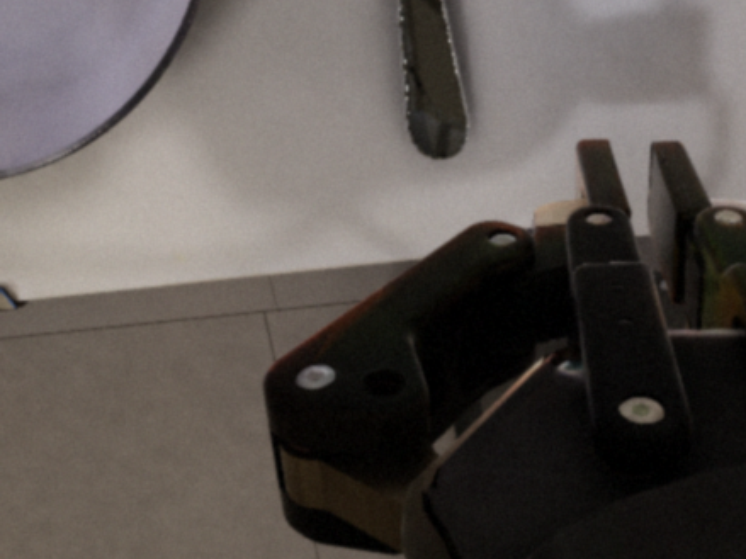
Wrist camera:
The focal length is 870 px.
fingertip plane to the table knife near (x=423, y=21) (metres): 0.070
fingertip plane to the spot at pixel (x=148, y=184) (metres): 0.072
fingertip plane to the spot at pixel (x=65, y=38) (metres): 0.064
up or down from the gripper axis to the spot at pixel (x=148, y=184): down
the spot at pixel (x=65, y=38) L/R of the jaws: left
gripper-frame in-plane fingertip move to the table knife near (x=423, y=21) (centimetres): left: 5.3 / up: 1.9
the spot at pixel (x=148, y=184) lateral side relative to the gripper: left
